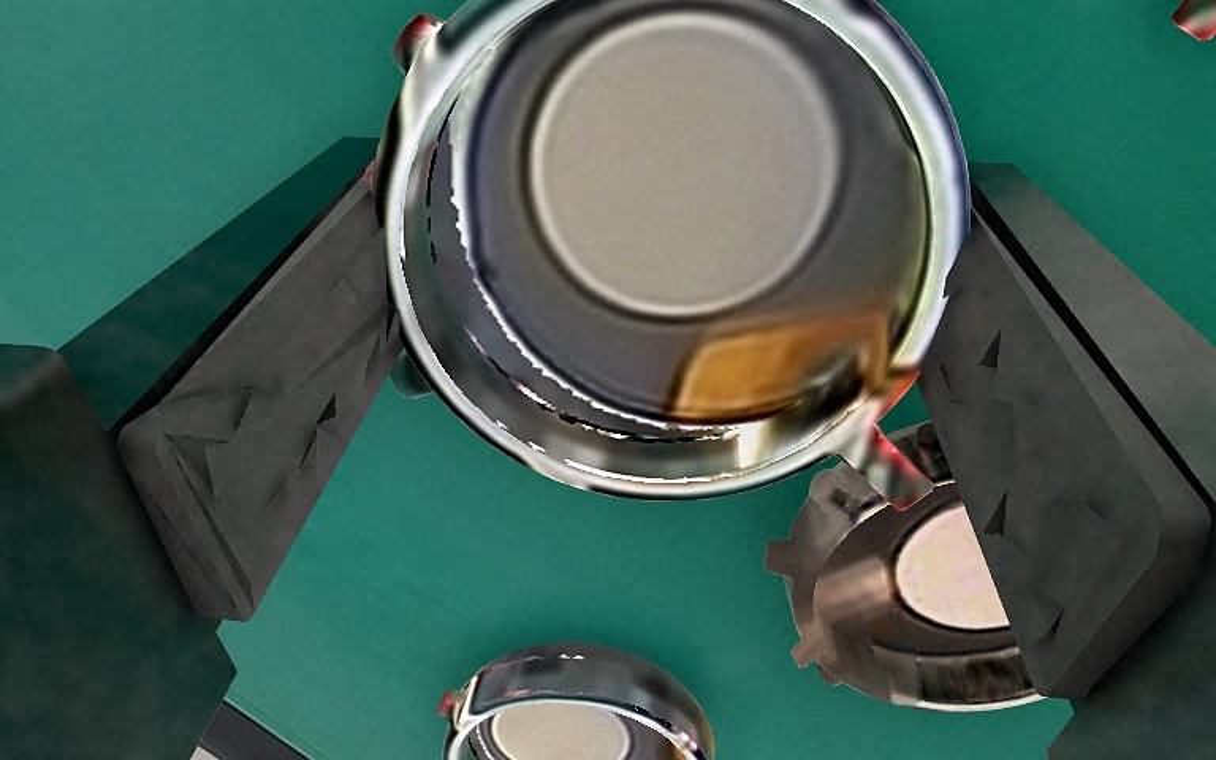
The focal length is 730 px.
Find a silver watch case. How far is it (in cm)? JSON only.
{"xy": [580, 263], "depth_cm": 6.6}
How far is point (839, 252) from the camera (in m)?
0.063
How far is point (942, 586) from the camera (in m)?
0.105
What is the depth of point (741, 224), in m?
0.063
